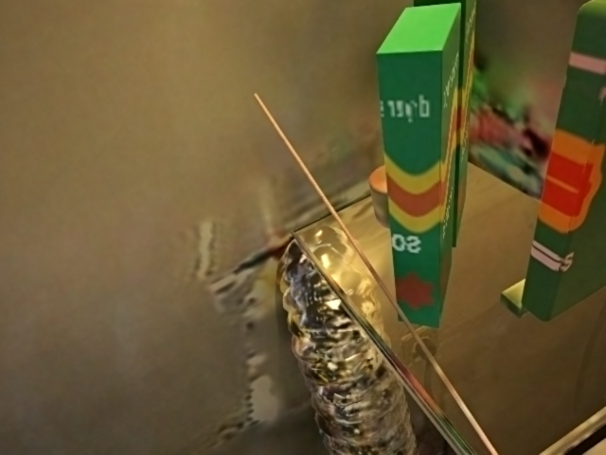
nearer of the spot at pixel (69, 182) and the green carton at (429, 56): green carton at (429, 56)
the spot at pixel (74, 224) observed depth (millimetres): 363
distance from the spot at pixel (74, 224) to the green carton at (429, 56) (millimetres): 304
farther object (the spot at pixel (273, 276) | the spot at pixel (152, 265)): spot at pixel (273, 276)
